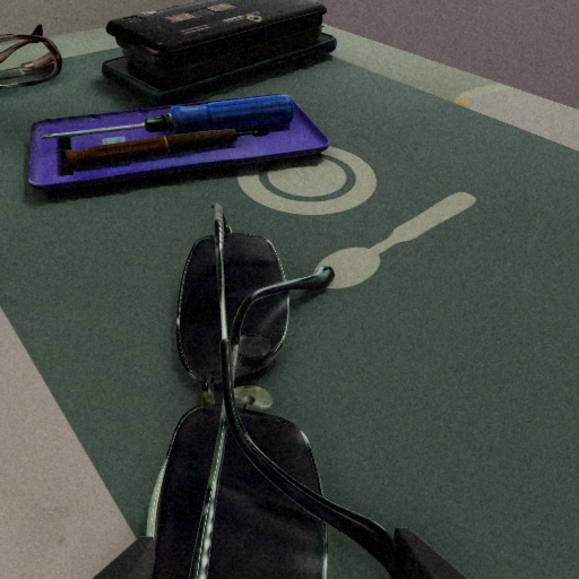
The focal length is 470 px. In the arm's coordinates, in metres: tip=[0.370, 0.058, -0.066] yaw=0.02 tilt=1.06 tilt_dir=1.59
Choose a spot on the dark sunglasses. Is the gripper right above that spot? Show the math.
Dark sunglasses: at (234, 504)
Spot straight below the gripper: (273, 570)
Offset right in the picture ≈ -0.010 m
Offset up in the picture ≈ 0.012 m
Picture right, in the arm's axes = (cos(yaw), sin(yaw)) = (cos(0.02), sin(0.02)) = (1.000, 0.020)
Picture up, in the arm's axes = (-sin(yaw), cos(yaw)) = (-0.020, 1.000)
Move = offset right × picture right + offset up × picture up = -0.010 × (1.000, 0.020) + 0.012 × (-0.020, 1.000) = (-0.010, 0.012) m
Goal = tip + move = (0.370, 0.058) + (-0.010, 0.012) = (0.360, 0.070) m
Distance to move = √((-0.010)² + 0.012²) = 0.016 m
Lined up (within 0.02 m)? 0.016 < 0.02, so yes
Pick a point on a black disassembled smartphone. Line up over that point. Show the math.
Black disassembled smartphone: at (221, 27)
Spot straight below the gripper: (273, 570)
Offset right in the picture ≈ -0.039 m
Offset up in the picture ≈ 0.297 m
Picture right, in the arm's axes = (cos(yaw), sin(yaw)) = (cos(0.02), sin(0.02)) = (1.000, 0.020)
Picture up, in the arm's axes = (-sin(yaw), cos(yaw)) = (-0.020, 1.000)
Move = offset right × picture right + offset up × picture up = -0.039 × (1.000, 0.020) + 0.297 × (-0.020, 1.000) = (-0.045, 0.296) m
Goal = tip + move = (0.370, 0.058) + (-0.045, 0.296) = (0.325, 0.354) m
Distance to move = √((-0.045)² + 0.296²) = 0.299 m
Already lined up (within 0.02 m)? 0.299 ≥ 0.02, so no
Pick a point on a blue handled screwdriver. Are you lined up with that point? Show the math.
Blue handled screwdriver: at (266, 105)
Spot straight below the gripper: (273, 570)
Offset right in the picture ≈ -0.008 m
Offset up in the picture ≈ 0.227 m
Picture right, in the arm's axes = (cos(yaw), sin(yaw)) = (cos(0.02), sin(0.02)) = (1.000, 0.020)
Picture up, in the arm's axes = (-sin(yaw), cos(yaw)) = (-0.020, 1.000)
Move = offset right × picture right + offset up × picture up = -0.008 × (1.000, 0.020) + 0.227 × (-0.020, 1.000) = (-0.013, 0.227) m
Goal = tip + move = (0.370, 0.058) + (-0.013, 0.227) = (0.357, 0.285) m
Distance to move = √((-0.013)² + 0.227²) = 0.227 m
Lined up (within 0.02 m)? 0.227 ≥ 0.02, so no
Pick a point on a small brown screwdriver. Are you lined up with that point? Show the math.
Small brown screwdriver: at (144, 148)
Spot straight below the gripper: (273, 570)
Offset right in the picture ≈ -0.068 m
Offset up in the picture ≈ 0.186 m
Picture right, in the arm's axes = (cos(yaw), sin(yaw)) = (cos(0.02), sin(0.02)) = (1.000, 0.020)
Picture up, in the arm's axes = (-sin(yaw), cos(yaw)) = (-0.020, 1.000)
Move = offset right × picture right + offset up × picture up = -0.068 × (1.000, 0.020) + 0.186 × (-0.020, 1.000) = (-0.072, 0.185) m
Goal = tip + move = (0.370, 0.058) + (-0.072, 0.185) = (0.298, 0.243) m
Distance to move = √((-0.072)² + 0.185²) = 0.199 m
Lined up (within 0.02 m)? 0.199 ≥ 0.02, so no
